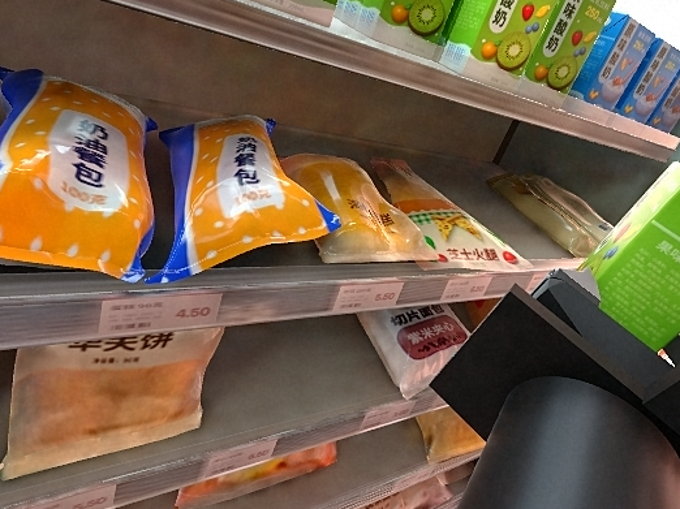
[INFO] depth at the point at (x=137, y=1): 19.1 cm
[INFO] depth at the cream bread packet @ (x=69, y=132): 24.8 cm
[INFO] depth at the point at (x=409, y=190): 44.1 cm
[INFO] depth at the point at (x=352, y=123): 57.0 cm
[INFO] depth at the point at (x=186, y=9): 19.7 cm
